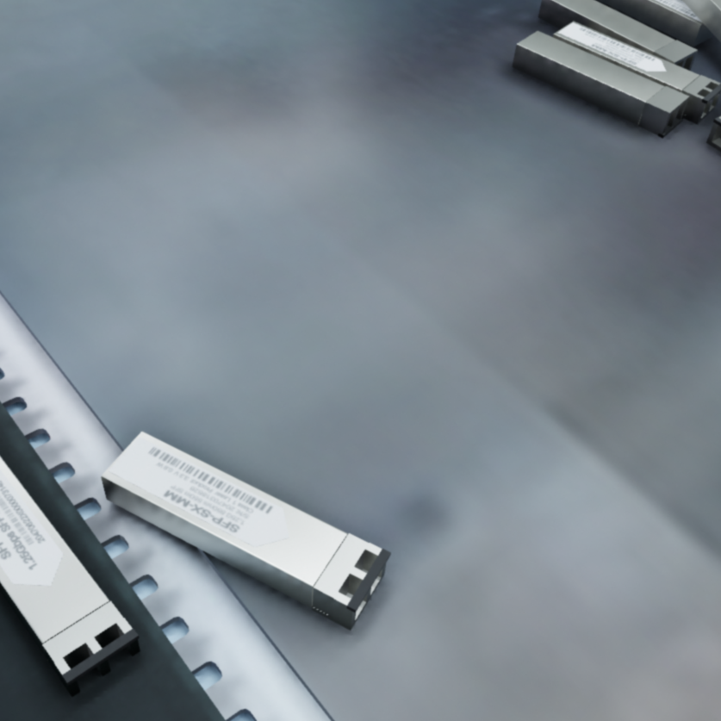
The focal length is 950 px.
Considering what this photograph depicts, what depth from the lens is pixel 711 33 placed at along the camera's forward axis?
0.34 meters

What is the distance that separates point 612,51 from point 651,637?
0.684 feet

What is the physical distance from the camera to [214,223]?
0.26 meters

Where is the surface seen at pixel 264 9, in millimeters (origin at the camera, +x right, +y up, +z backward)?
(-34, 123, -338)

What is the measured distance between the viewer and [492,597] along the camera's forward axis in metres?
0.18

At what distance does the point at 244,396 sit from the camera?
0.21 meters

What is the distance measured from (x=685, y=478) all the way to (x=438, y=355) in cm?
6.2

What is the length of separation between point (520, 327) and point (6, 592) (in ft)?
0.43

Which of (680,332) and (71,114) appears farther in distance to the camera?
(71,114)

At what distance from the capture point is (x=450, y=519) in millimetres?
195

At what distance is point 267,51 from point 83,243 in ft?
0.36

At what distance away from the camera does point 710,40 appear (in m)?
0.35

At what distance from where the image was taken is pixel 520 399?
0.719 feet

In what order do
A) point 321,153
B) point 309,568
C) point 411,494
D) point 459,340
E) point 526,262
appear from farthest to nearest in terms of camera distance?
1. point 321,153
2. point 526,262
3. point 459,340
4. point 411,494
5. point 309,568

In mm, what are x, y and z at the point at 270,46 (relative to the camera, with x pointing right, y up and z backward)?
(-30, 104, -320)

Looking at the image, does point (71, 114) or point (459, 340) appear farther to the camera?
point (71, 114)

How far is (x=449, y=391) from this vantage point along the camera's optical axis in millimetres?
219
